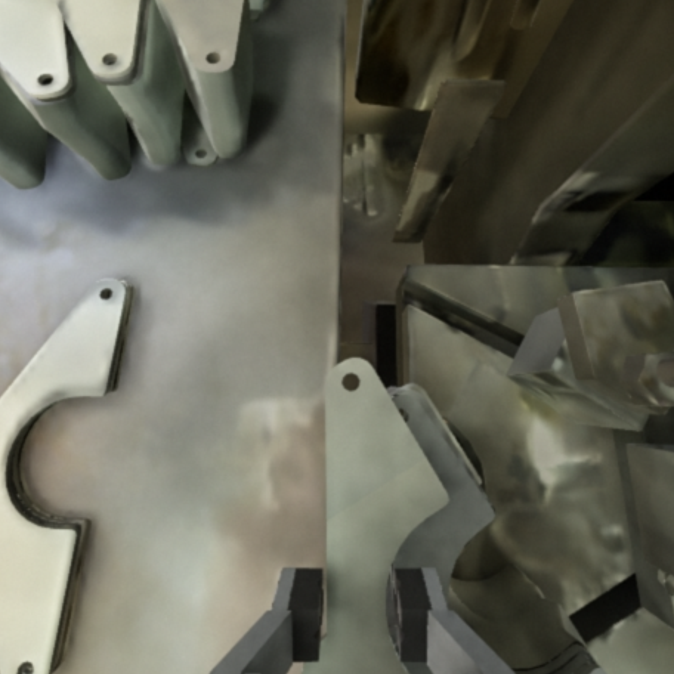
Prompt: The point at (586, 155) is how far from the camera? Report lengths in inches.
Response: Looks like 6 inches.

Prompt: Is the gap between the camera and the point at (277, 399) smaller than 10 inches?
Response: yes

Prompt: In this image, is the grey metal plate at (387, 479) over 11 inches away from the camera?
Response: no

Prompt: What depth does the camera see the point at (300, 290) at? Report lengths in inches.
Response: About 8 inches.

Prompt: If you measured straight from the grey metal plate at (387, 479) to the point at (206, 82) with a ruler, what would you get? Report lengths in inches.
Response: approx 8 inches

Prompt: what depth is the point at (621, 203) at
Report lengths in inches.
Response: I'd estimate 7 inches.

